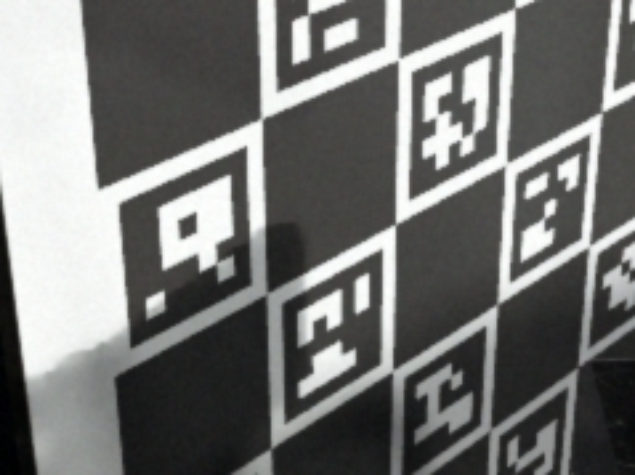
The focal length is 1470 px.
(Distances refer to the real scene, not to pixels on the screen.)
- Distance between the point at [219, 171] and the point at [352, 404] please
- Somewhere around 4.2 centimetres.
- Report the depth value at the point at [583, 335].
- Its depth is about 20.6 centimetres.
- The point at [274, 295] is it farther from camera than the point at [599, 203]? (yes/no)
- No.
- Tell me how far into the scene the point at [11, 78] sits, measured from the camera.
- That's 11.8 centimetres.
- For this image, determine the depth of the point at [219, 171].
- Depth: 13.9 centimetres.
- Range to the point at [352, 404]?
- Looks like 17.0 centimetres.
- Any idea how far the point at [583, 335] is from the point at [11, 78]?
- Looks like 11.1 centimetres.
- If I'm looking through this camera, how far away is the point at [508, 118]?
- That's 17.3 centimetres.
